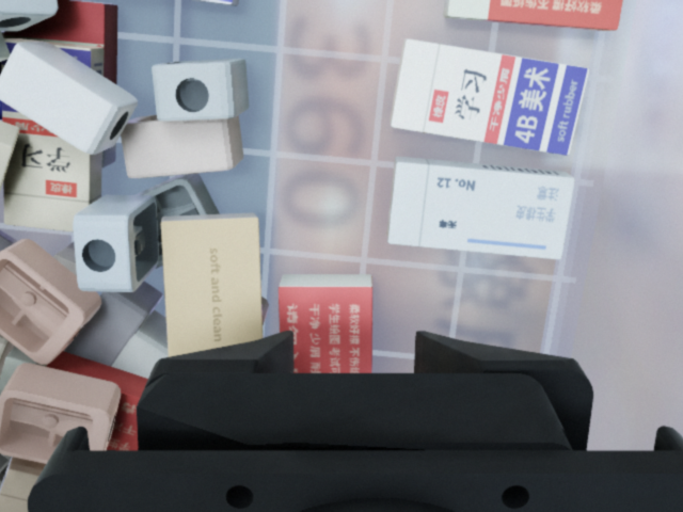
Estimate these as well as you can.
How far back from the lens is the pink sharpener located at (17, 287)? (Unit: m) Digits only.
=> 0.204
distance camera the grey sharpener located at (226, 81)
(Unit: m) Digits only.
=> 0.194
The point at (70, 294): more than 0.4 meters from the lens or not?
=> No.
